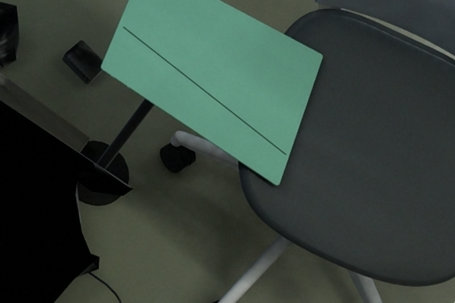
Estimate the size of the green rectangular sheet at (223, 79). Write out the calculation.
Real span ≈ 37.2 cm
Edges: (118, 24), (300, 120)
Span in pixels = √((300 - 118)² + (120 - 24)²) = 206 px
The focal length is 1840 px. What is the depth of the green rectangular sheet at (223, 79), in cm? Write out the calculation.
Depth = focal length · real span / span in pixels = 1840 · 37.2 / 206 = 332.3 cm
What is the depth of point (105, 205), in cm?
373.4
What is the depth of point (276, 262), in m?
3.813
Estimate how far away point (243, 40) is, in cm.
336.7
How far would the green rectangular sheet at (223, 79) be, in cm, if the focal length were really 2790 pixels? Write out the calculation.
Depth = focal length · real span / span in pixels = 2790 · 37.2 / 206 = 503.8 cm
